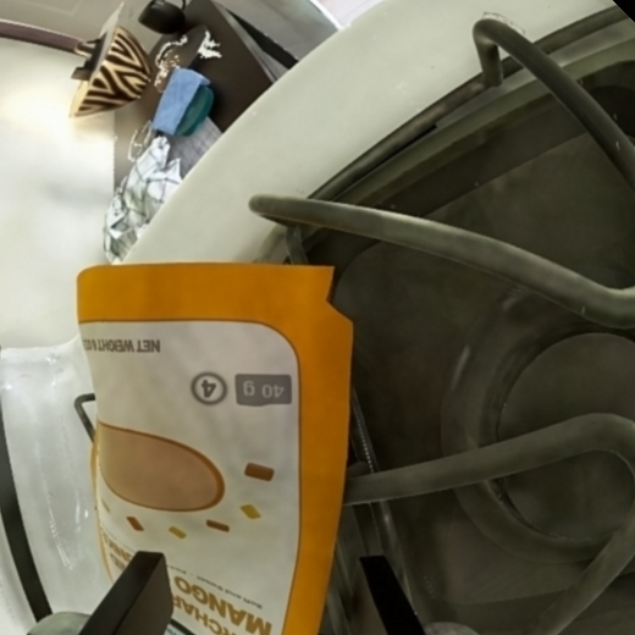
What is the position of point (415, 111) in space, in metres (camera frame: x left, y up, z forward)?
(-0.041, 0.084, 0.119)

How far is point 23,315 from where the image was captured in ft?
1.500

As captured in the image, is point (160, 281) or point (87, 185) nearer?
point (160, 281)

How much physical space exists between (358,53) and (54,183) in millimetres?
833

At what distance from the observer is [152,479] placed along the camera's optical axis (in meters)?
0.088

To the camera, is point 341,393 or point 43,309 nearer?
point 341,393

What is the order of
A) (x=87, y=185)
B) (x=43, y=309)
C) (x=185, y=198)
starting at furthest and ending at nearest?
(x=87, y=185), (x=43, y=309), (x=185, y=198)

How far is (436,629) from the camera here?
0.142 feet

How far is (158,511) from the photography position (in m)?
0.091

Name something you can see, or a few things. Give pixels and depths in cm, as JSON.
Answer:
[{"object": "grate", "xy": [452, 243], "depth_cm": 7.0}, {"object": "orange packet", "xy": [174, 357], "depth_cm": 8.2}, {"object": "zebra striped bowl", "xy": [121, 72], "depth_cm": 60.2}, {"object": "blue cloth", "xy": [178, 97], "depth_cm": 53.4}]

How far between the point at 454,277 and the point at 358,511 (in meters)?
0.105

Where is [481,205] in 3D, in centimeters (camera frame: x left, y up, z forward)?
(-6.5, 4.6, 12.2)

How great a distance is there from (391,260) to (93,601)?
1.305 feet

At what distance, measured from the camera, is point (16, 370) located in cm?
25.8

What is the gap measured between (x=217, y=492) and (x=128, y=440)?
0.103ft

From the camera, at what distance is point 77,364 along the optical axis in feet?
0.992

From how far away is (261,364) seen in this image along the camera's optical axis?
8.8 centimetres

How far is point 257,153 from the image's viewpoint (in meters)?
0.159
